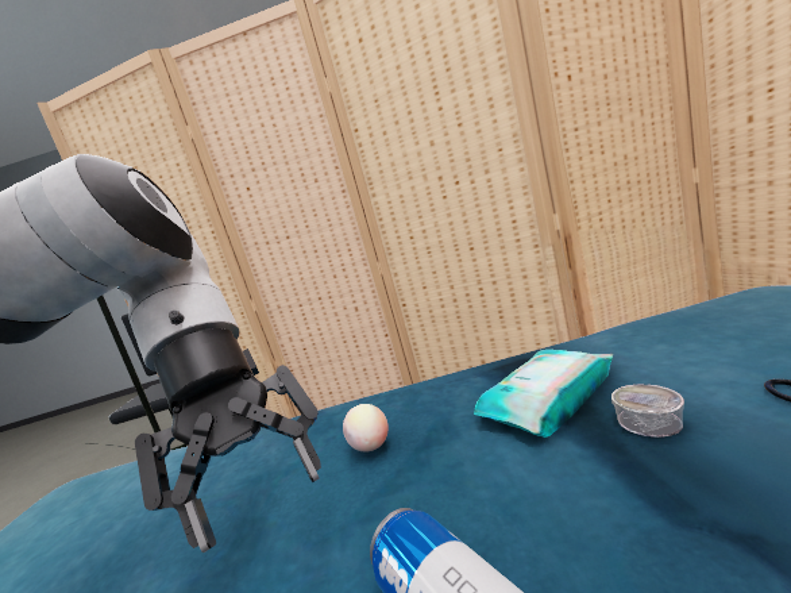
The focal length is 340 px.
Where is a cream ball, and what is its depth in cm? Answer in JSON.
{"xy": [358, 428], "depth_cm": 44.6}
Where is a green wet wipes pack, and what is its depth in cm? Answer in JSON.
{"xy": [562, 384], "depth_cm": 43.0}
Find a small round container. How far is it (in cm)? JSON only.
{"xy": [656, 427], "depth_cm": 34.7}
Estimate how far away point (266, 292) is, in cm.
122.3
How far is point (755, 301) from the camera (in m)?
0.558
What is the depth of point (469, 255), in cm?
107.4
